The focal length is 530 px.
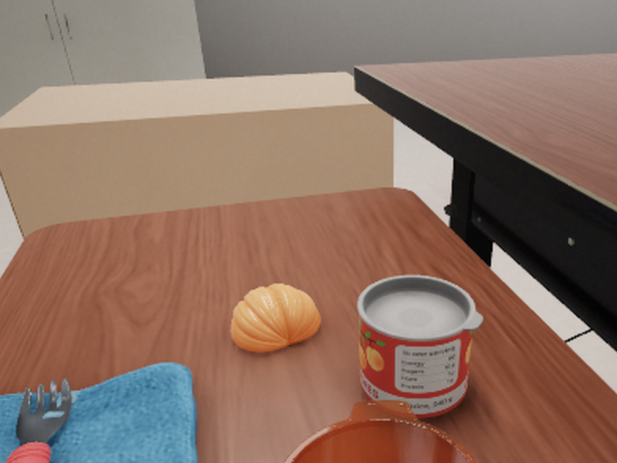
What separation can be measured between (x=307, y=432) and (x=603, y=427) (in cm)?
16.0

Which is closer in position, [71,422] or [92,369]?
[71,422]

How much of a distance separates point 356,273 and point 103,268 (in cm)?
21.4

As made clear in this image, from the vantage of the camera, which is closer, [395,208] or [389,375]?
[389,375]

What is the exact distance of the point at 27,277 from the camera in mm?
468

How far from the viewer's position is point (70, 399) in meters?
0.303

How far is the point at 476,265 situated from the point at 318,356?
0.173 metres

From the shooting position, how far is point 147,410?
0.956 feet

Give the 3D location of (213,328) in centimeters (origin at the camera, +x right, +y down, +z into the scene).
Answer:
(-6.5, 6.9, 38.0)

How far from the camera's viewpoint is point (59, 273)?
18.59 inches

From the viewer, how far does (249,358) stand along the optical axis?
0.345 meters

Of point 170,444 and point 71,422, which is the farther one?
point 71,422

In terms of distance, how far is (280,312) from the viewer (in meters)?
0.350

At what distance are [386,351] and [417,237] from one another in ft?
0.782

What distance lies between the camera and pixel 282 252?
18.92 inches

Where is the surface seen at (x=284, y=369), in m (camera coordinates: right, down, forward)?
(-0.014, 0.087, 0.332)

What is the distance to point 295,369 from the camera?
33.1 cm
